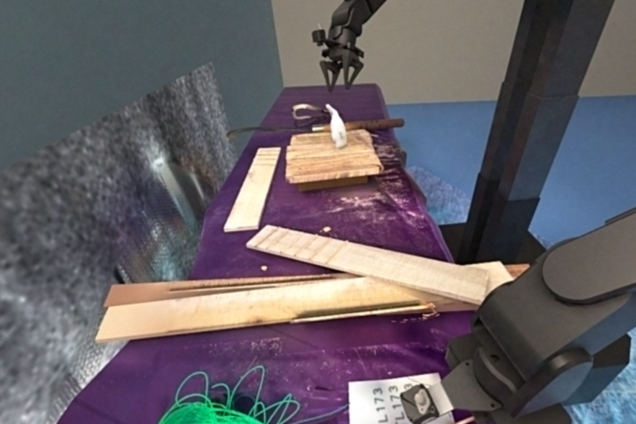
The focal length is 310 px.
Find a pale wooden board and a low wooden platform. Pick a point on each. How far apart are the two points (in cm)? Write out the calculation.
Pale wooden board: at (439, 274), depth ≈ 49.5 cm
Low wooden platform: at (316, 181), depth ≈ 79.5 cm
Difference across the image ≈ 29.0 cm
Depth difference = 79.5 - 49.5 = 30.0 cm
Total distance = √(difference across the image² + depth difference²) = √(29.0² + 30.0²) = 41.7 cm
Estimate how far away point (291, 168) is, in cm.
75.8
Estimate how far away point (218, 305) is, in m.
0.495
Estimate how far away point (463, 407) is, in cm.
28.0
